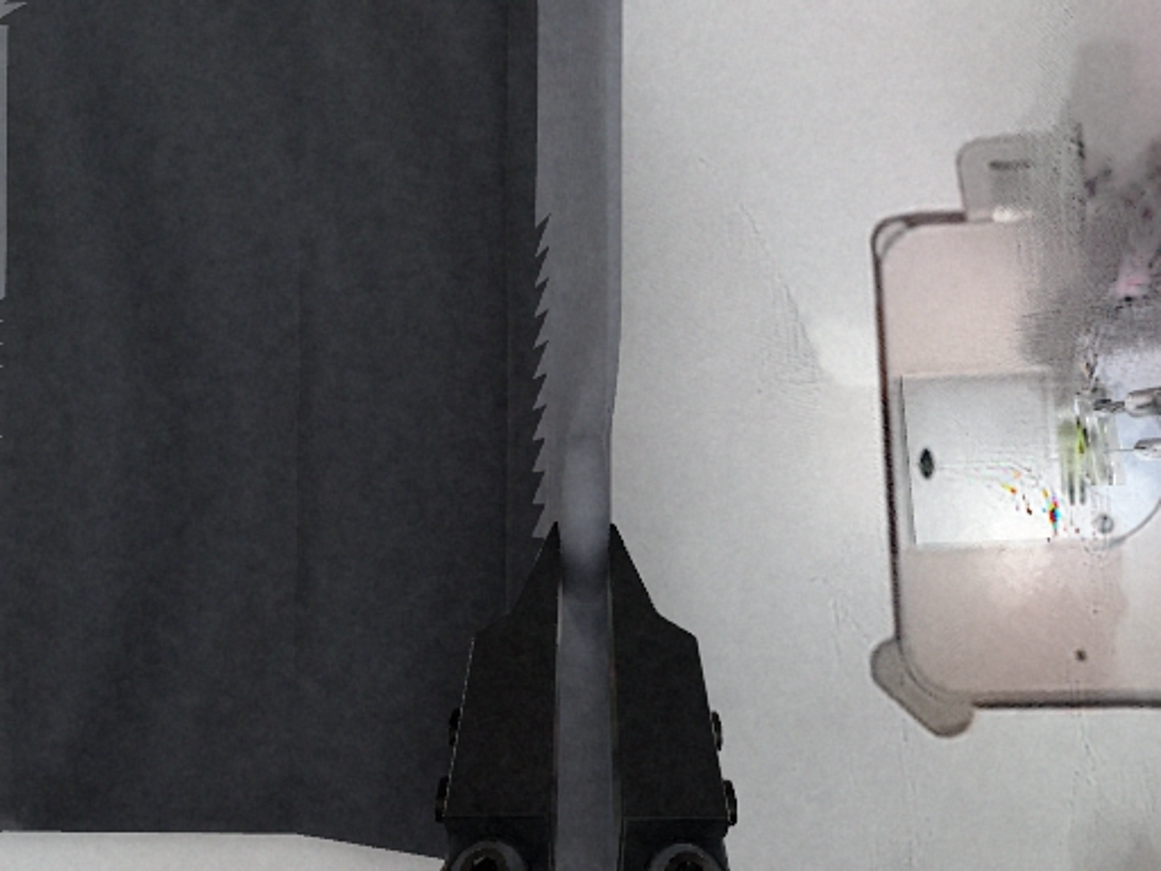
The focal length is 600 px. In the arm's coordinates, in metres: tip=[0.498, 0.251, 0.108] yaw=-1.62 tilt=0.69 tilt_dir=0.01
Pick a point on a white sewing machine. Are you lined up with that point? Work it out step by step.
White sewing machine: at (1094, 418)
Where the gripper would land if lowered straight down: (596, 502)
Gap right in the image ≈ 0.181 m
Gap up in the image ≈ 0.031 m
Image right, in the arm's axes = (cos(yaw), sin(yaw)) = (cos(-1.62), sin(-1.62)) = (-0.049, -0.999)
Image up, in the arm's axes = (-sin(yaw), cos(yaw)) = (0.999, -0.049)
Move = gap right × image right + gap up × image up = 0.181 × (-0.049, -0.999) + 0.031 × (0.999, -0.049) = (0.022, -0.182) m
New position = tip + move = (0.498, 0.251) + (0.022, -0.182) = (0.520, 0.069) m
Distance to move = √(0.022² + (-0.182)²) = 0.183 m
Lined up (within 0.02 m)? 0.183 ≥ 0.02, so no
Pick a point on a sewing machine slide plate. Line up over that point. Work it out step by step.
Sewing machine slide plate: at (996, 445)
Where the gripper would land if lowered straight down: (596, 502)
Gap right in the image ≈ 0.148 m
Gap up in the image ≈ 0.021 m
Image right, in the arm's axes = (cos(yaw), sin(yaw)) = (cos(-1.62), sin(-1.62)) = (-0.049, -0.999)
Image up, in the arm's axes = (-sin(yaw), cos(yaw)) = (0.999, -0.049)
Move = gap right × image right + gap up × image up = 0.148 × (-0.049, -0.999) + 0.021 × (0.999, -0.049) = (0.014, -0.149) m
New position = tip + move = (0.498, 0.251) + (0.014, -0.149) = (0.512, 0.102) m
Distance to move = √(0.014² + (-0.149)²) = 0.150 m
Lined up before moving (within 0.02 m)? 0.150 ≥ 0.02, so no
